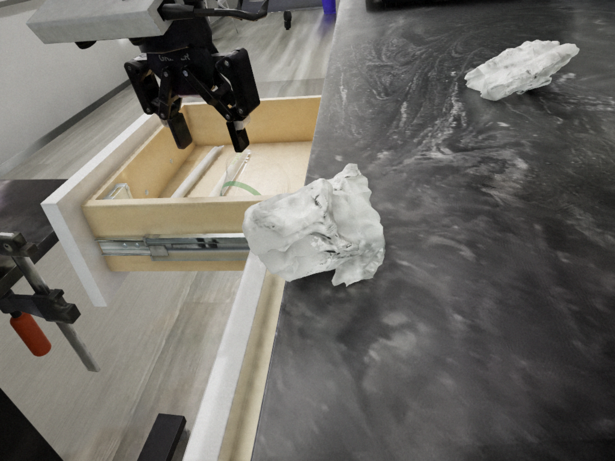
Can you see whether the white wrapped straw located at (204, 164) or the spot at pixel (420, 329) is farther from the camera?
white wrapped straw located at (204, 164)

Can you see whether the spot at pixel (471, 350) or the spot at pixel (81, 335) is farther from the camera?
spot at pixel (81, 335)

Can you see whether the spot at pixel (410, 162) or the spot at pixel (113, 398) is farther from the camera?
spot at pixel (113, 398)

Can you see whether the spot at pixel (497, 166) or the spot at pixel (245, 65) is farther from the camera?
spot at pixel (245, 65)

